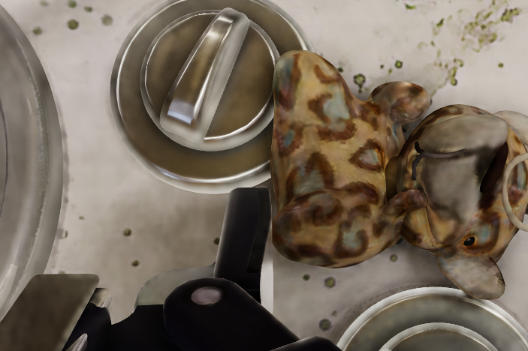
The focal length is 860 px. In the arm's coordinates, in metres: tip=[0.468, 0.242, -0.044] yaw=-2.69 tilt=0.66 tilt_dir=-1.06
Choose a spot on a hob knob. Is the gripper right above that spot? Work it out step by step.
Hob knob: at (227, 103)
Where the gripper would land: (444, 218)
Gap right in the picture ~ -0.049 m
Gap up in the picture ~ 0.034 m
Picture right, in the arm's axes = (cos(yaw), sin(yaw)) = (cos(-2.69), sin(-2.69)) = (-0.900, -0.436)
Picture up, in the arm's axes = (-sin(yaw), cos(yaw)) = (0.436, -0.900)
Move = gap right * picture right + gap up * picture up = -0.049 * (-0.900, -0.436) + 0.034 * (0.436, -0.900) = (0.059, -0.009) m
Target = tip + move = (0.468, 0.242) + (0.059, -0.009) = (0.527, 0.233) m
Distance to move = sqrt(0.059**2 + (-0.009)**2) = 0.060 m
Lined up (within 0.02 m)? 0.060 >= 0.02, so no
